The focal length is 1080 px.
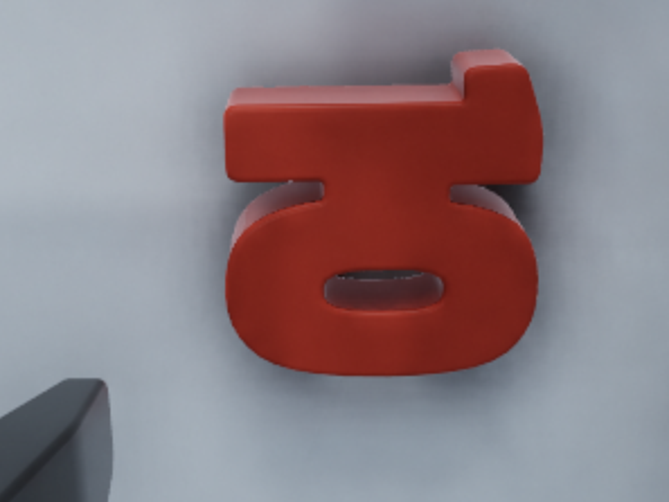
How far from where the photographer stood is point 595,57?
0.135m

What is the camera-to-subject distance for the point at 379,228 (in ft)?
0.420

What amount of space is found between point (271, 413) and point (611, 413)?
0.048 m

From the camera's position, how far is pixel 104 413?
10.4cm

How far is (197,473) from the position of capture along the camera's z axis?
0.501 feet

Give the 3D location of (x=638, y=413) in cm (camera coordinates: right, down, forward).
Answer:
(4.3, 2.3, 15.1)

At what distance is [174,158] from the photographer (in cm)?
13.7

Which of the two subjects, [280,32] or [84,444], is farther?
[280,32]

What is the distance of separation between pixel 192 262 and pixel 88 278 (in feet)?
0.046

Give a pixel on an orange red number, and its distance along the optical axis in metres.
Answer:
(474, 309), 0.132 metres

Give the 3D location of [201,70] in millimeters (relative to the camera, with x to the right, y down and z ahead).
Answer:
(-17, -22, 134)

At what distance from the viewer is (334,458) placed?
0.152m

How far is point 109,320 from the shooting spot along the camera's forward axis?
5.69 inches

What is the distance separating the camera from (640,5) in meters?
0.133

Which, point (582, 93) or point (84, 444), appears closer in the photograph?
point (84, 444)

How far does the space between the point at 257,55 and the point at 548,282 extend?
49 millimetres

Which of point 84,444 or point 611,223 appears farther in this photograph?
point 611,223
